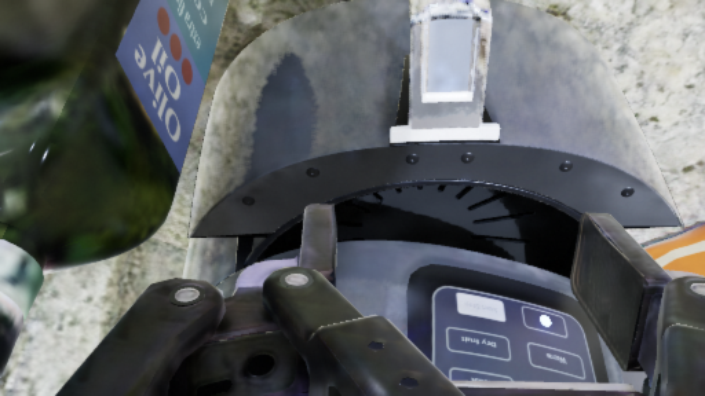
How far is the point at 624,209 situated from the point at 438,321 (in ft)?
0.34

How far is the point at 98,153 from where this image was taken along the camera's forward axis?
0.21 metres

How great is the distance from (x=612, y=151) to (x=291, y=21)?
0.631 ft

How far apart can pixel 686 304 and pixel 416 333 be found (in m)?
0.18

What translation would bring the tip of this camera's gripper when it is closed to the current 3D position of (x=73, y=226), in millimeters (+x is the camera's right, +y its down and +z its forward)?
(-112, -1, 41)

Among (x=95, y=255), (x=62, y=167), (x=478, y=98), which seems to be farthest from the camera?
(x=478, y=98)

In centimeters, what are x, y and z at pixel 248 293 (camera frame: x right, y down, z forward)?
(-1.9, 1.8, 12.8)

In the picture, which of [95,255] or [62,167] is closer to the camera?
[62,167]

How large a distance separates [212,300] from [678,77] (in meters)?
0.43

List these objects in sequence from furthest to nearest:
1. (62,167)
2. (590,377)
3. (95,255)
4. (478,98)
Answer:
(590,377), (478,98), (95,255), (62,167)

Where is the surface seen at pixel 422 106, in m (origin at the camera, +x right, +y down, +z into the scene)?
(0.029, -0.038, 0.283)

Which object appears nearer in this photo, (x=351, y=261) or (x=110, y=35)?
(x=110, y=35)

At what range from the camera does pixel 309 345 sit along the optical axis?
4.07 inches

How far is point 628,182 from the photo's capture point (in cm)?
31.0

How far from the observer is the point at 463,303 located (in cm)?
30.8

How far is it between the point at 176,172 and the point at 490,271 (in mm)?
154

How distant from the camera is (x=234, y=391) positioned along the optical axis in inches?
4.71

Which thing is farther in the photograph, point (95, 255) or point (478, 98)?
point (478, 98)

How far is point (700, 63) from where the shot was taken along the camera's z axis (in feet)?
1.48

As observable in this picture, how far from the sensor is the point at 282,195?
31.5 cm

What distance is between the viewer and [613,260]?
0.479 feet

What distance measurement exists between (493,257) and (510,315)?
32 mm

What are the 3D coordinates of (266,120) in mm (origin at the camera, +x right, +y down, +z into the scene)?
(-42, -38, 333)

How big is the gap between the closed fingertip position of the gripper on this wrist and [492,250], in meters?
0.29

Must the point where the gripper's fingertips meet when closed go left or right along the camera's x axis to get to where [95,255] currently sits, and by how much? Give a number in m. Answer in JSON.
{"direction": "left", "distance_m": 0.110}

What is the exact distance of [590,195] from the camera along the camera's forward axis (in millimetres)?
316

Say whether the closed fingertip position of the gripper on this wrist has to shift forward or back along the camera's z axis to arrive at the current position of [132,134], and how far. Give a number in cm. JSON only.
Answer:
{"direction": "forward", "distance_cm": 5.7}
